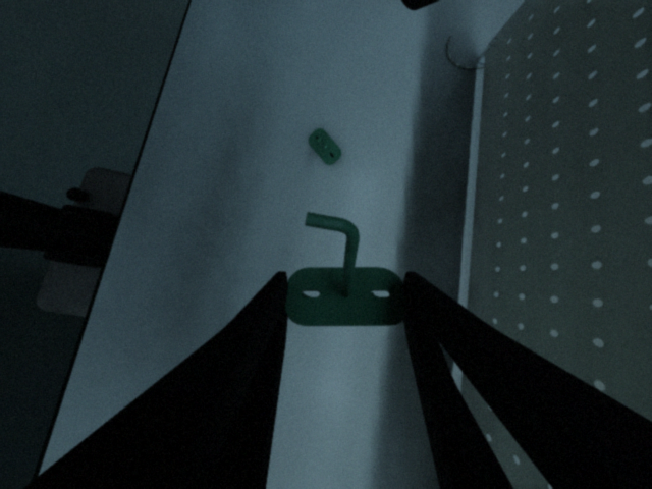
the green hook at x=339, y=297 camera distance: 3.3 inches.
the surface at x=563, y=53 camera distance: 8.3 inches.
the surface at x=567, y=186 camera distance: 7.3 inches.
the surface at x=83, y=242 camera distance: 23.5 inches.
